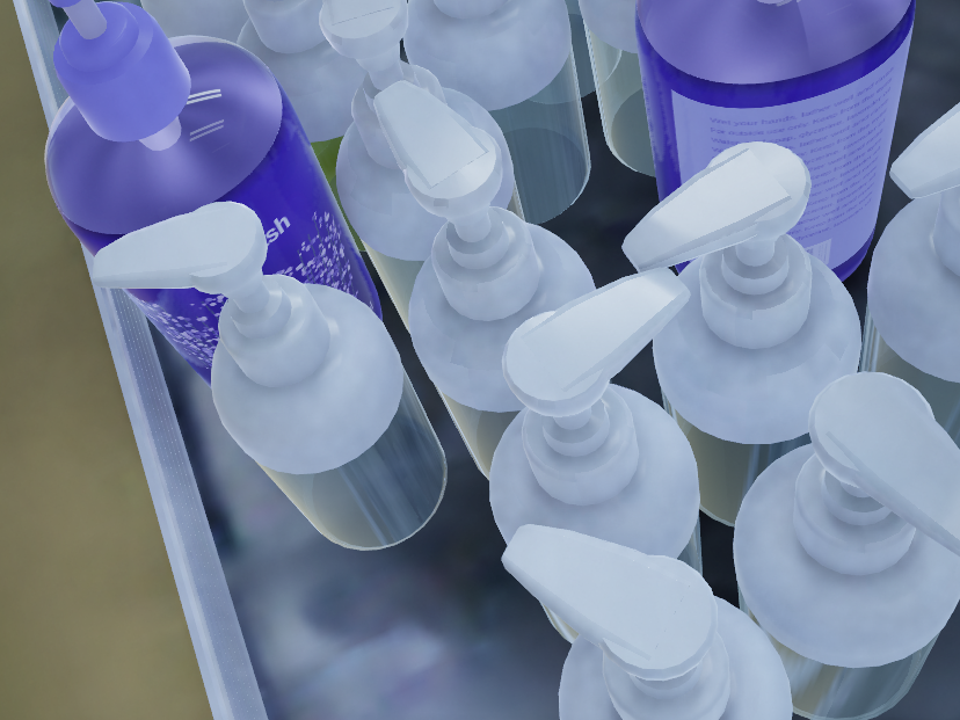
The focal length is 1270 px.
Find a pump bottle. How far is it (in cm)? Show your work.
Position in the image: (339, 440)
Opposite edges: (264, 470), (408, 377)
Size in the image = sqrt((408 - 264)**2 + (470 - 377)**2) = 171 px
Actual size ~ 5.0 cm
Depth = focal length * actual size / size in the image = 1270 * 5.0 / 171 = 37.1 cm
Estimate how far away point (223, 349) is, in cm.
35.7
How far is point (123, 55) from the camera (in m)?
0.324
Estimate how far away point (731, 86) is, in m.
0.330
